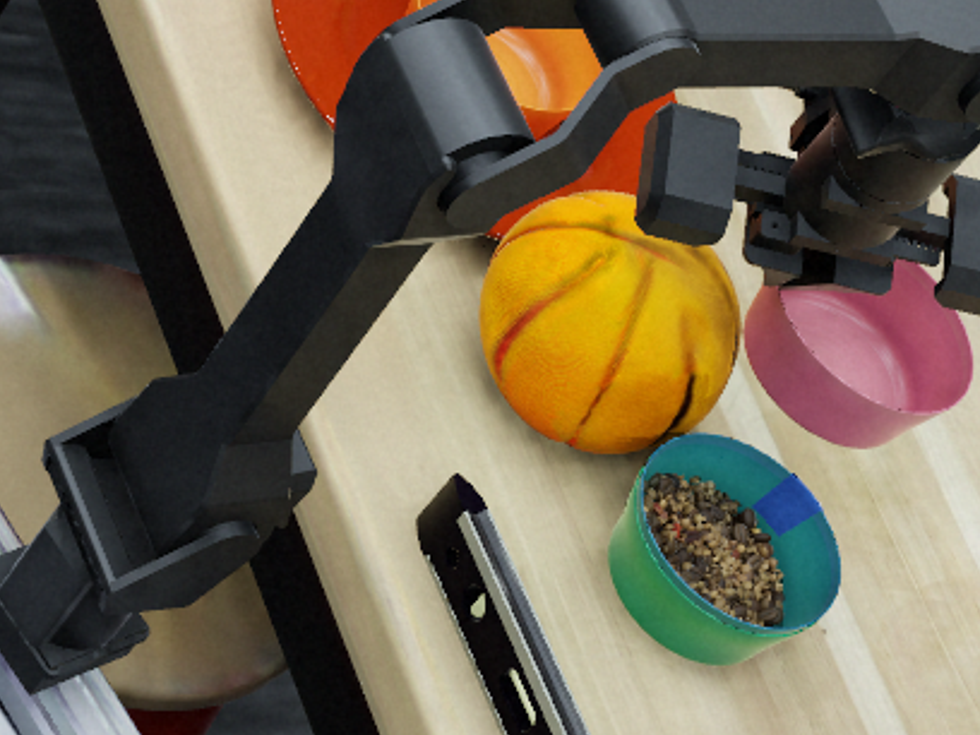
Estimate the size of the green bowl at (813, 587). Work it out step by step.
True size: about 11.7 cm
Opposite edges: (639, 472), (799, 632)
Size in the image = sqrt((799 - 639)^2 + (632 - 472)^2) = 226 px
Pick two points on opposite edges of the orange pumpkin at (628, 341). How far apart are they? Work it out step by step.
True size: about 13.7 cm
Opposite edges: (495, 254), (717, 400)
Size in the image = sqrt((717 - 495)^2 + (400 - 254)^2) = 266 px
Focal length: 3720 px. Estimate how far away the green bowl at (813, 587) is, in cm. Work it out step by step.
Distance from the camera = focal length * true size / size in the image = 3720 * 11.7 / 226 = 192.6 cm
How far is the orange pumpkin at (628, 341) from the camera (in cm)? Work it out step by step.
Distance from the camera = focal length * true size / size in the image = 3720 * 13.7 / 266 = 191.6 cm
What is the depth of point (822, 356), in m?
1.875
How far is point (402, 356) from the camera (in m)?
1.916
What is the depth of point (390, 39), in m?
1.482
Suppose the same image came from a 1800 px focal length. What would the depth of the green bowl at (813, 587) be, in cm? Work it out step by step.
Distance from the camera = focal length * true size / size in the image = 1800 * 11.7 / 226 = 93.2 cm
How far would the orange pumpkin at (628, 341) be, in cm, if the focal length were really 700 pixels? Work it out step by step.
Distance from the camera = focal length * true size / size in the image = 700 * 13.7 / 266 = 36.1 cm
